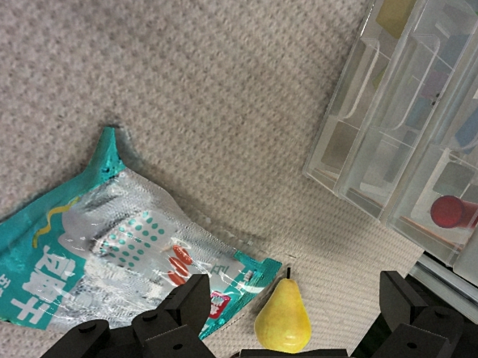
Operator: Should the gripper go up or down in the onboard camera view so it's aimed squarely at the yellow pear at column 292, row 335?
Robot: Shift down, then it points at the yellow pear.
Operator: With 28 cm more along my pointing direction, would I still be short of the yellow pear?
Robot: No
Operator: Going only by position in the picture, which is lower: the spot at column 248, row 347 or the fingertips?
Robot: In the picture, the spot at column 248, row 347 appears lower than the fingertips.
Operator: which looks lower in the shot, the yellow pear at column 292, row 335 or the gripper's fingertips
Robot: In the shot, the yellow pear at column 292, row 335 appears lower than the gripper's fingertips.
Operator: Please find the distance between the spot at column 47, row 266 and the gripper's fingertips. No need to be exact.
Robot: It measures 19 cm.
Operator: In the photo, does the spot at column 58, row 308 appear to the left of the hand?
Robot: Yes
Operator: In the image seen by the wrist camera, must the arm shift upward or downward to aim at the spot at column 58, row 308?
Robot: Head down to aim at the spot at column 58, row 308.
